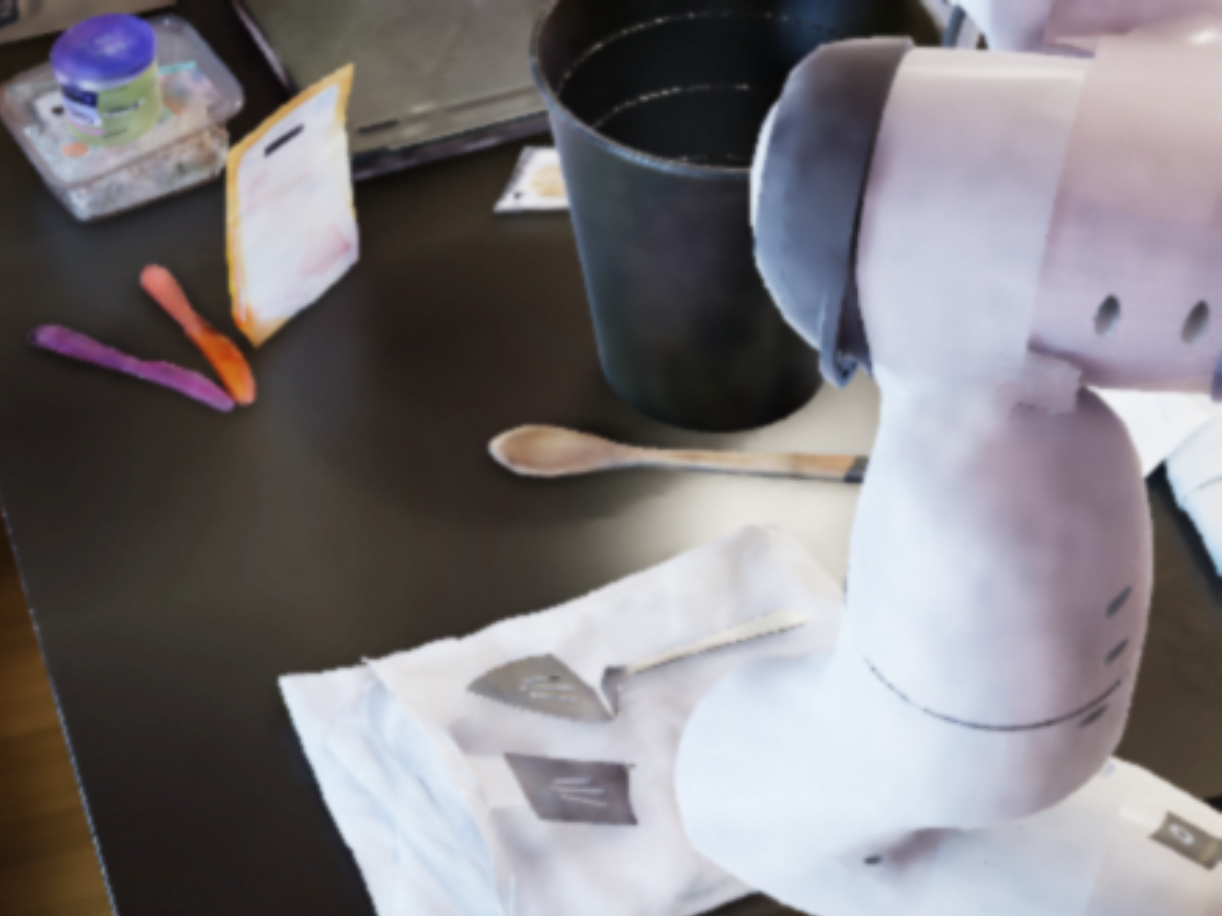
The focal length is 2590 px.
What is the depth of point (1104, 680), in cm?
93.0
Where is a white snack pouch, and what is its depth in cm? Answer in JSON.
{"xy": [296, 263], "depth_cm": 194.9}
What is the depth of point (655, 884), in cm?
156.2
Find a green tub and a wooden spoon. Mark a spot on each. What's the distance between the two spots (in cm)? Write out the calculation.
Green tub: pixel (108, 45), depth ≈ 201.9 cm
Wooden spoon: pixel (519, 456), depth ≈ 184.3 cm
Offset in the image plane ≈ 44.9 cm
Depth offset = 201.9 − 184.3 = 17.6 cm
Total distance = √(offset in the image plane² + depth offset²) = √(44.9² + 17.6²) = 48.2 cm
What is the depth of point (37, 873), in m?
2.565
